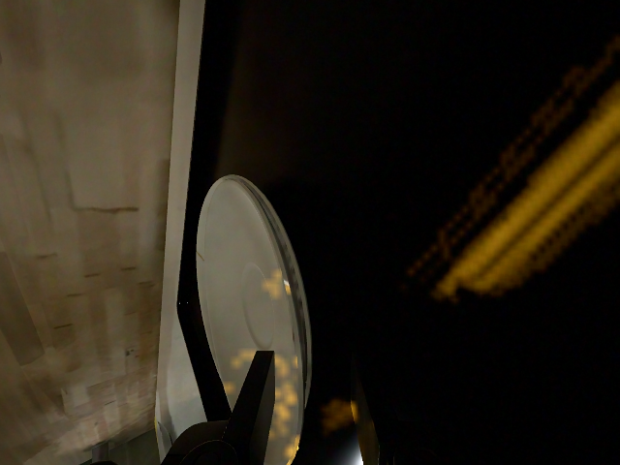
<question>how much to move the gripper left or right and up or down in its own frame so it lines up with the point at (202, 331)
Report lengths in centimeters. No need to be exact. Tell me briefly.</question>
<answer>Move 13cm left and 9cm down.</answer>
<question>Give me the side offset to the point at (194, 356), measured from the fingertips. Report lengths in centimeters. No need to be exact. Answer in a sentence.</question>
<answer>The side offset from the fingertips to the point at (194, 356) works out to 14cm left.</answer>
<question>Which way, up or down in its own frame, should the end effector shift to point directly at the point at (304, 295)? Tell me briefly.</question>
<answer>Move the gripper up.</answer>
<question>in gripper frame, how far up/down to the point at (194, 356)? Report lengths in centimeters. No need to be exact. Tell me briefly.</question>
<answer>You'd move 12cm down.</answer>
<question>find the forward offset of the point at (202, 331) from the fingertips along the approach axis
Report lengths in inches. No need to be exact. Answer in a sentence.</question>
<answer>The remaining forward travel before the fingers are even with the point at (202, 331) is 8in.</answer>
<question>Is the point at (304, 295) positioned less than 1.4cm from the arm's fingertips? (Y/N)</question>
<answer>N</answer>
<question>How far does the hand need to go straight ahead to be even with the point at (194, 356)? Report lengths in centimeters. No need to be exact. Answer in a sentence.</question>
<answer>For the fingertips to be even with the point at (194, 356), the arm must advance 21cm.</answer>
